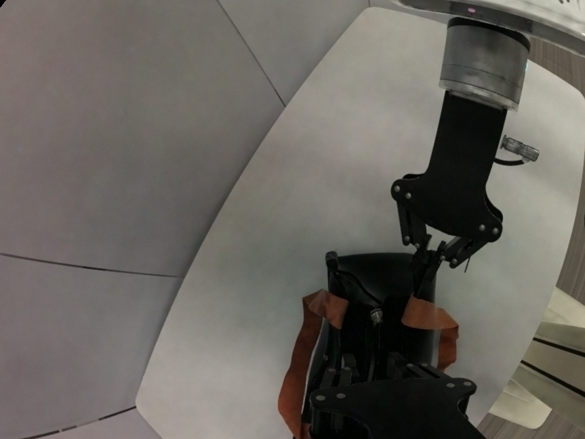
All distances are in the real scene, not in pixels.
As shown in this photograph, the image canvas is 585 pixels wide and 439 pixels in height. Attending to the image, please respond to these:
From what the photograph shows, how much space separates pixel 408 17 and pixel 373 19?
87 mm

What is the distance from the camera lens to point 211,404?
407mm

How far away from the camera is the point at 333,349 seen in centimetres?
22.4

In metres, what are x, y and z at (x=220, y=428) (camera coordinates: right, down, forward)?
(-0.149, 0.399, 0.389)

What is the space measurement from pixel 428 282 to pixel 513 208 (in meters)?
0.269

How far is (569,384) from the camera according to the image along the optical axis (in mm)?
251

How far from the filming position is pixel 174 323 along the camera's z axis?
1.551 ft

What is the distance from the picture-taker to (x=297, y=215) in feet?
1.439

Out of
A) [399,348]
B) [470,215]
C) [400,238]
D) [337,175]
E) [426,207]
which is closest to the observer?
[470,215]

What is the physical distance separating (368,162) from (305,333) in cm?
28.5

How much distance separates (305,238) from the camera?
1.393ft

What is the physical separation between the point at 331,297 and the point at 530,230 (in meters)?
0.358

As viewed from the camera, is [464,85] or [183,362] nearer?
[464,85]

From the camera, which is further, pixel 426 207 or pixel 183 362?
pixel 183 362

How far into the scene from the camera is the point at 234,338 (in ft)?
1.389

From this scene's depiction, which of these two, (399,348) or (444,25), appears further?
(444,25)

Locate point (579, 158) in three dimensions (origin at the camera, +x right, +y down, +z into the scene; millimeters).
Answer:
(540, -130, 281)

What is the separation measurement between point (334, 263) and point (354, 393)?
11.7 centimetres

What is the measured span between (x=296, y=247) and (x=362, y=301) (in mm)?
134

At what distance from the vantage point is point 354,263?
0.343 metres

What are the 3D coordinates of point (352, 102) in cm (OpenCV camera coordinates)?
(11.0, -22.1, 45.8)

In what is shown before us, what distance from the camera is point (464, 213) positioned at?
0.515 feet

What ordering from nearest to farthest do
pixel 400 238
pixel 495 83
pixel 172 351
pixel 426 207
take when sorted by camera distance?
pixel 495 83, pixel 426 207, pixel 400 238, pixel 172 351
